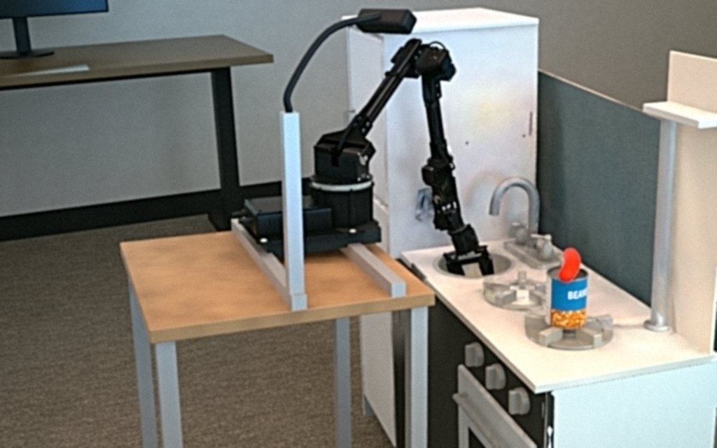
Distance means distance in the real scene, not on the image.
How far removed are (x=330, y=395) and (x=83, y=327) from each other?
0.904m

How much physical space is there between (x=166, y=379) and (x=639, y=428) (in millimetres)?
677

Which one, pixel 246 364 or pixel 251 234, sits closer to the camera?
pixel 251 234

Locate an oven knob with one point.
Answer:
[518, 404]

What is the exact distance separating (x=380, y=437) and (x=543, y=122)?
2.631 feet

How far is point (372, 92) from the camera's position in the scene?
188.0cm

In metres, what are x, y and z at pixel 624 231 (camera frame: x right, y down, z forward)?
(0.463, 0.013, 1.676)

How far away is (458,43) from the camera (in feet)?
5.898

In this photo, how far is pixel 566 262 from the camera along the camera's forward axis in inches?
56.22

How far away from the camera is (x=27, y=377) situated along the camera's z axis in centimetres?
256.8

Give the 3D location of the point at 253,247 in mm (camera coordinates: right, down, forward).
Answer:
(-160, 36, 1475)

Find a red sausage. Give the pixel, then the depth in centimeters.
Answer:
(568, 273), 140.4 centimeters

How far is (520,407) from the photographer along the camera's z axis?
1.397 metres

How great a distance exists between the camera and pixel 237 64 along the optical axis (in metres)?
3.079

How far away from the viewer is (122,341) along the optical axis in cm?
277.3

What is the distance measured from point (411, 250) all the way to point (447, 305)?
0.268 metres

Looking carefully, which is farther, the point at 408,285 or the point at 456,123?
the point at 456,123

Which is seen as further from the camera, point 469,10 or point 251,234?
point 469,10

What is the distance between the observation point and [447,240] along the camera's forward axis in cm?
190.4
